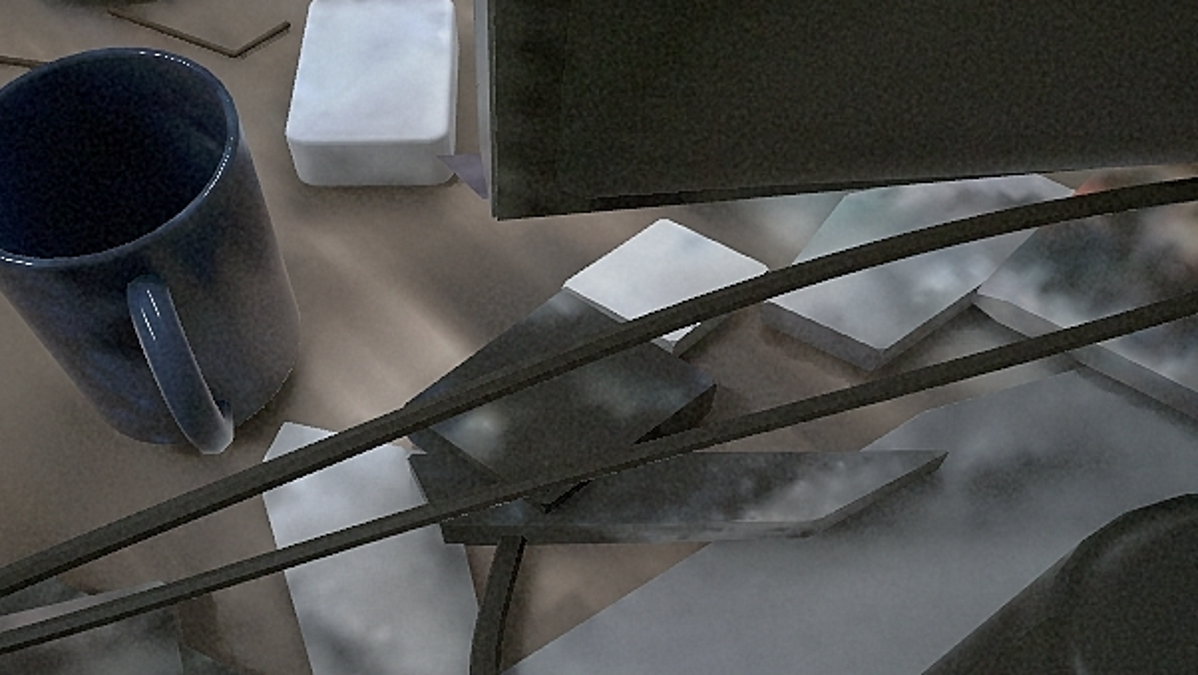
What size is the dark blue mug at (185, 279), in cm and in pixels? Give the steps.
Actual size ~ 12.2 cm
Opposite edges: (22, 75), (276, 393)
Size in pixels = sqrt((276 - 22)**2 + (393 - 75)**2) = 407 px
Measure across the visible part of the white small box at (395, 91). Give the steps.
Actual size ~ 6.8 cm
Opposite edges: (292, 91), (457, 91)
Size in pixels = 457 - 292 = 165 px
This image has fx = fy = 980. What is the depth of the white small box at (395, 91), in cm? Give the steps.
Distance from the camera = focal length * actual size / size in pixels = 980 * 6.8 / 165 = 40.4 cm
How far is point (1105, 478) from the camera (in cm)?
33.9
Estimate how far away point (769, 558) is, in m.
0.32
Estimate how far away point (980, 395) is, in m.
0.36
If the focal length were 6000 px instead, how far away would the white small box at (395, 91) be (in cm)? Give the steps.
Distance from the camera = focal length * actual size / size in pixels = 6000 * 6.8 / 165 = 247.3 cm
